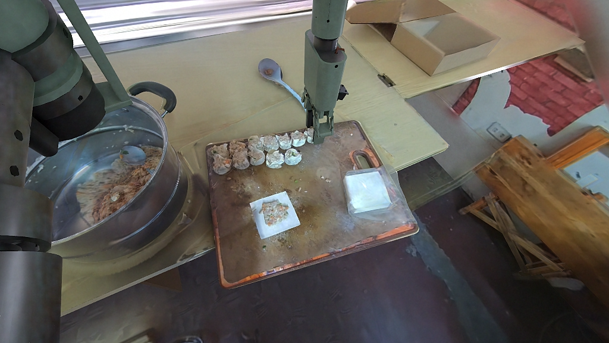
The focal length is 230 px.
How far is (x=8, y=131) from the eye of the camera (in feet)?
0.358

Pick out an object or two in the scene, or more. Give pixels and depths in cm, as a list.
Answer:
- brown cutting board (308, 194): 45.8 cm
- brown cardboard box (424, 48): 71.8 cm
- metal spoon (131, 154): 47.2 cm
- light blue spoon (270, 68): 67.2 cm
- dumpling wrapper (282, 215): 42.4 cm

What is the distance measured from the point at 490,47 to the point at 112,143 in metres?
1.158

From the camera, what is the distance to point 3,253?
0.083 m

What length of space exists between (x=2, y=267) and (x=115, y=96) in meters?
0.173

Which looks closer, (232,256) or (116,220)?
(116,220)

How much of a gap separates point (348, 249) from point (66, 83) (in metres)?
0.400

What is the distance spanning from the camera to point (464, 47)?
0.722 metres

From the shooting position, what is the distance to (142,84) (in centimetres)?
40.1

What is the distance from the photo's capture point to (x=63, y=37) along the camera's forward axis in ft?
0.469

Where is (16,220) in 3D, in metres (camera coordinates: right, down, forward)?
(-0.117, 0.020, 0.093)

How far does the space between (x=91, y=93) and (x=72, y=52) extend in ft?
0.095

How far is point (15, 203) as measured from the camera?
94 mm

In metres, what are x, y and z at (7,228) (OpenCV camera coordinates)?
(-0.116, 0.022, 0.089)

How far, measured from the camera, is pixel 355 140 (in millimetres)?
547

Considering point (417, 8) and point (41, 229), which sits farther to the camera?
point (417, 8)

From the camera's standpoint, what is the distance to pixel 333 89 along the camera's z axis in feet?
1.201

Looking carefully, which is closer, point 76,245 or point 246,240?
point 76,245
